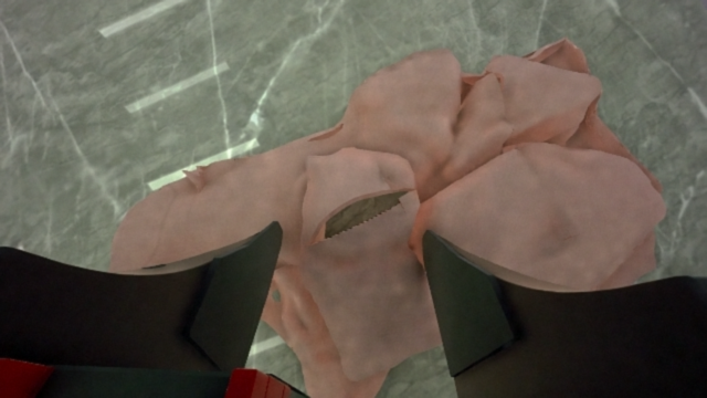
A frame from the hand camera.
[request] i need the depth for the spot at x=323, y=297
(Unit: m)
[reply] The depth is 0.147 m.
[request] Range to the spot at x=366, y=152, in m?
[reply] Around 0.148 m.
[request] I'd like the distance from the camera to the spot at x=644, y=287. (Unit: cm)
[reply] The spot at x=644, y=287 sits about 3.7 cm away.
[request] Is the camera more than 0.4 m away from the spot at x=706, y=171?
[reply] no
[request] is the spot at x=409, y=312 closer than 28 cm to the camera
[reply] yes
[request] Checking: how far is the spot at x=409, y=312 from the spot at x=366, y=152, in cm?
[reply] That's roughly 9.7 cm.
